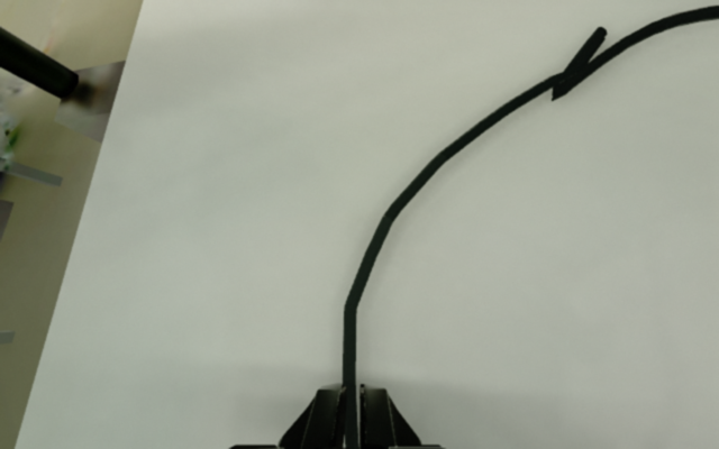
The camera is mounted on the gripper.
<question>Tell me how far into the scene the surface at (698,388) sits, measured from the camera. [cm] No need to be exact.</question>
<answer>Looks like 11 centimetres.</answer>
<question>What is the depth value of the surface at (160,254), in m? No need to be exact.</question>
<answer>Roughly 0.18 metres from the viewpoint.</answer>
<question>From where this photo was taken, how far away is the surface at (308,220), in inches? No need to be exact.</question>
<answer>Looks like 6 inches.</answer>
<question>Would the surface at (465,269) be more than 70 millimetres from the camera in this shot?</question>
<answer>yes</answer>
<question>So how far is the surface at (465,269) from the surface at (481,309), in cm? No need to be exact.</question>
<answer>Straight line: 2 centimetres.</answer>
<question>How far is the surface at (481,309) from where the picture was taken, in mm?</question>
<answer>Roughly 131 millimetres from the viewpoint.</answer>
